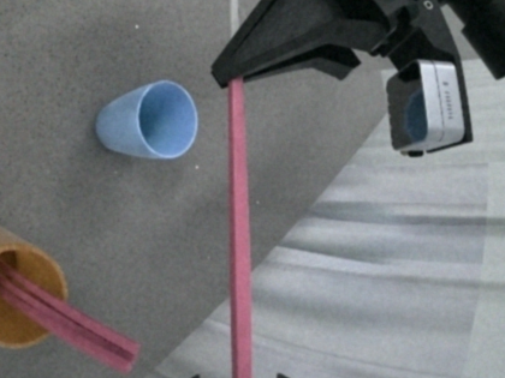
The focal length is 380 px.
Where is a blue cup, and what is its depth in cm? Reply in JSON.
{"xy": [167, 111], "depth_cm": 42.5}
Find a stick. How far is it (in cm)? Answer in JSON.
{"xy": [239, 288], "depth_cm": 16.1}
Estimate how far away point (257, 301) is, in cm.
60.5
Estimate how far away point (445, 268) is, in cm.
49.5
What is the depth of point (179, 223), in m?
0.51
